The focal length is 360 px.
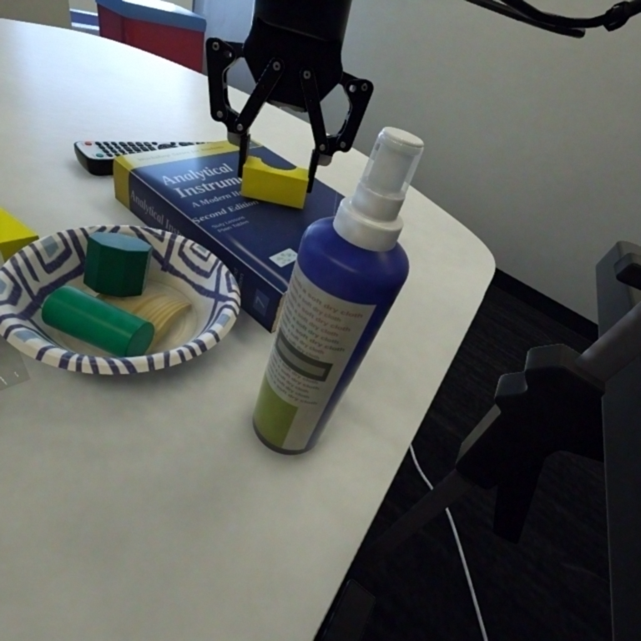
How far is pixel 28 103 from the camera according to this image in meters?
0.500

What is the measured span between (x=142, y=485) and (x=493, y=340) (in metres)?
1.856

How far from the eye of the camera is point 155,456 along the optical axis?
20.9cm

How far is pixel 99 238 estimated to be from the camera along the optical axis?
10.10 inches

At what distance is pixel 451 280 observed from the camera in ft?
1.542

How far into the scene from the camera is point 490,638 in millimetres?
863

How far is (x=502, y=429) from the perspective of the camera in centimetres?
20.2

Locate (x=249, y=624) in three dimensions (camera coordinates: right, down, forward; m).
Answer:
(-0.032, 0.139, 0.167)

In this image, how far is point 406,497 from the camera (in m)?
1.064

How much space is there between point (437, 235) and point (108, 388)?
0.491 m

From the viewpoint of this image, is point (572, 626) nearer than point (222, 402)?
No

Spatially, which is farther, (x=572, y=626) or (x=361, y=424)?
(x=572, y=626)

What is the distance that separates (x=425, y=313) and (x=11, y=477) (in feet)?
1.161

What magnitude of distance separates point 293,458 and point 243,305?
14.1cm

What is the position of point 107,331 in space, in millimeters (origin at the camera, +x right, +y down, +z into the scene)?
(-130, 7, 223)

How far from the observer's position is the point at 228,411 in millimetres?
243

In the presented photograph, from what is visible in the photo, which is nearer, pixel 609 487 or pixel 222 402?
pixel 609 487
